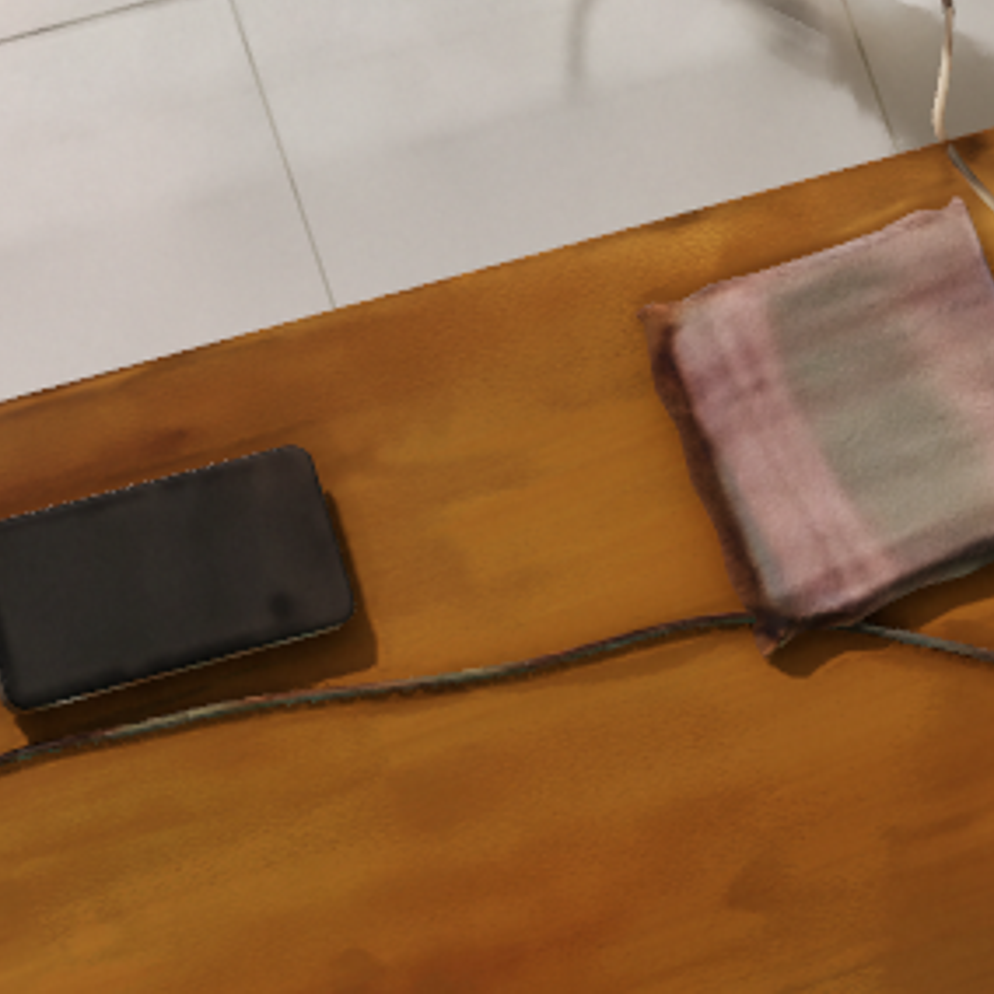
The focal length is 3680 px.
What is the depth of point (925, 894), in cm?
155.5
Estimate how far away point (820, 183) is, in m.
1.608
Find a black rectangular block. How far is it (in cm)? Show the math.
Pixel: (162, 596)
Opposite edges: (102, 494), (152, 678)
Size in pixels = sqrt((152 - 102)^2 + (678 - 494)^2) = 191 px
Actual size ≈ 7.8 cm
Distance from the camera = focal length * actual size / size in pixels = 3680 * 7.8 / 191 = 150.3 cm
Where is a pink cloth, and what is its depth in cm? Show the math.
Pixel: (883, 449)
Opposite edges: (800, 259), (923, 587)
Size in pixels = sqrt((923 - 800)^2 + (587 - 259)^2) = 350 px
Actual size ≈ 14.9 cm
Distance from the camera = focal length * actual size / size in pixels = 3680 * 14.9 / 350 = 156.7 cm
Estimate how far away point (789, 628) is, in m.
1.547
